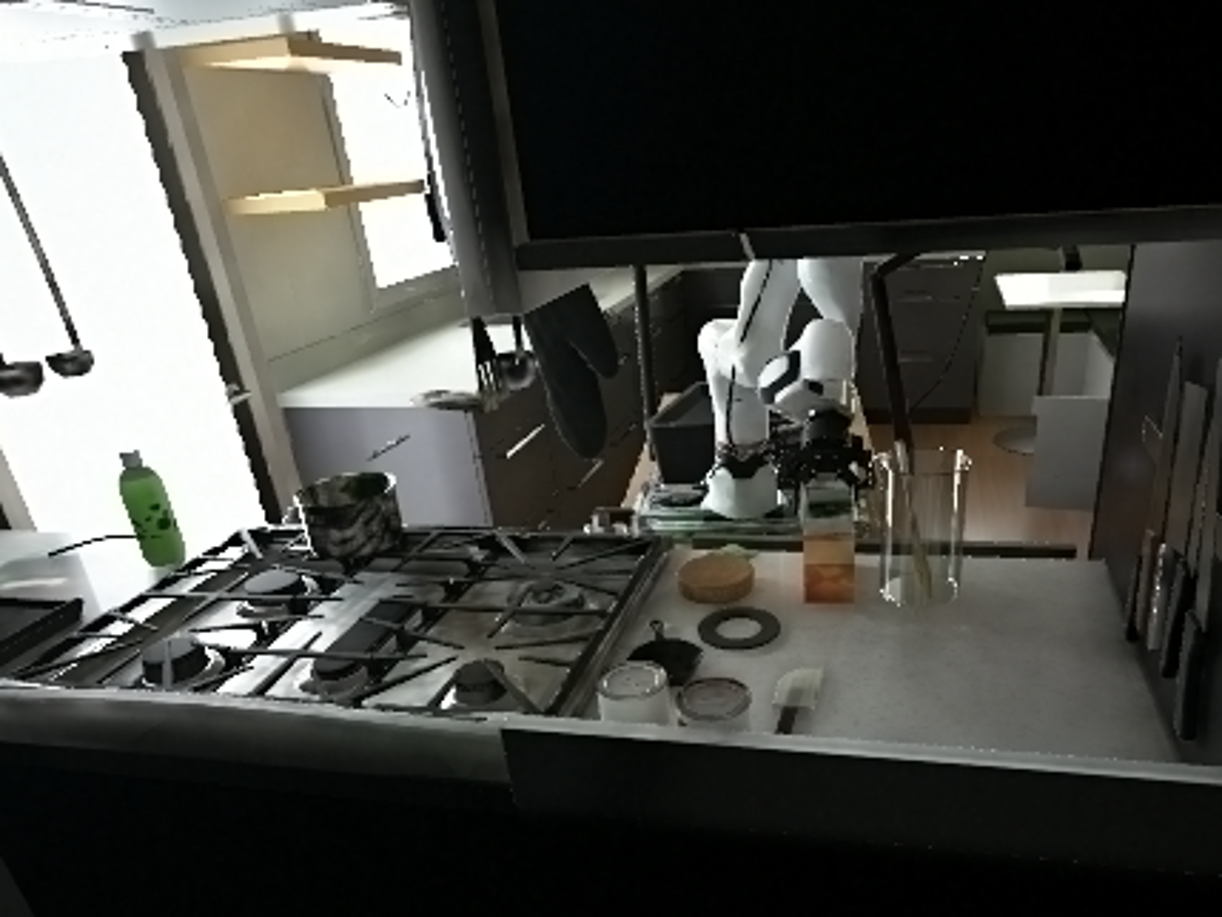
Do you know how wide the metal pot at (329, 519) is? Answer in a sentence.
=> I'd put it at 0.15 m.
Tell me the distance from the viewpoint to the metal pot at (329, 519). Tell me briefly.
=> 1.41 m or so.
